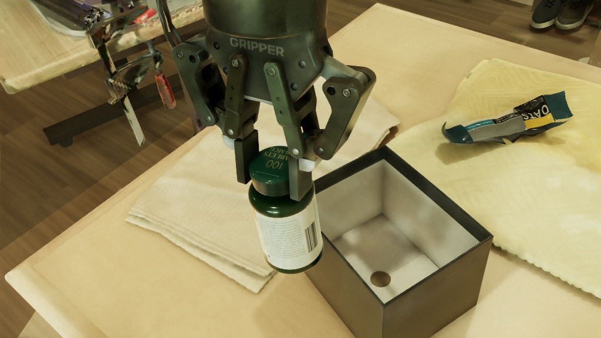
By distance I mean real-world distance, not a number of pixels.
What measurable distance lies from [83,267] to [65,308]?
53 mm

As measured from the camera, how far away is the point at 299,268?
443mm

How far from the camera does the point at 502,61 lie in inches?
32.77

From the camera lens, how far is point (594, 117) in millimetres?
718

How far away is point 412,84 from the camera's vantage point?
2.702 feet

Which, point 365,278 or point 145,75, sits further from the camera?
point 145,75

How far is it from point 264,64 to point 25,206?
173.1 cm

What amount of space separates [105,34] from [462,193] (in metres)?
0.600

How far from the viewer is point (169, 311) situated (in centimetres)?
57.5

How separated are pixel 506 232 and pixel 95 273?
18.01 inches

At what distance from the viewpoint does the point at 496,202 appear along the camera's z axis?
2.066ft

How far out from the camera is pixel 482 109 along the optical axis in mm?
747

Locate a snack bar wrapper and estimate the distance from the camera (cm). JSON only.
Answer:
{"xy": [522, 118], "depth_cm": 69.2}

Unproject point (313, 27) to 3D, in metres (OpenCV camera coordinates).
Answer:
(0.007, -0.080, 0.311)

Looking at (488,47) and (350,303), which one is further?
(488,47)

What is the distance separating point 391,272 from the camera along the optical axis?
57.9cm

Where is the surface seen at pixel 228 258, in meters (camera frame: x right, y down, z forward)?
(-0.080, 0.098, 0.605)

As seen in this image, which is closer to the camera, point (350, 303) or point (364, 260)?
point (350, 303)
